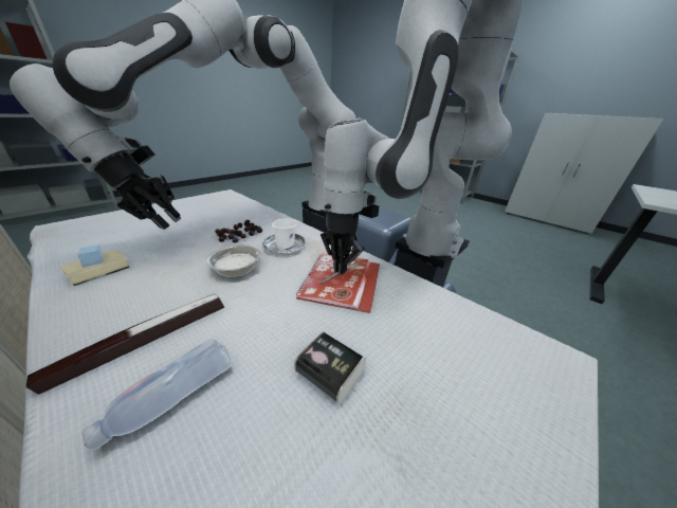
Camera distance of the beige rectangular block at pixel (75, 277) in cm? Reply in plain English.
In this image, the depth of the beige rectangular block at pixel (75, 277) is roughly 59.6 centimetres.
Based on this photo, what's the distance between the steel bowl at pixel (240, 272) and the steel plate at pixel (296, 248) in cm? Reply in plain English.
The direct distance between the steel bowl at pixel (240, 272) and the steel plate at pixel (296, 248) works out to 21.2 centimetres.
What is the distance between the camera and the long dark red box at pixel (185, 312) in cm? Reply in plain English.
The scene depth at the long dark red box at pixel (185, 312) is 50.2 centimetres.
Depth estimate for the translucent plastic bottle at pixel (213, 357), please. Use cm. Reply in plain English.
The depth of the translucent plastic bottle at pixel (213, 357) is 40.0 centimetres.
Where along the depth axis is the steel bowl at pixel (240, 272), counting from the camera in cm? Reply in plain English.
The distance from the camera to the steel bowl at pixel (240, 272) is 64.7 centimetres.
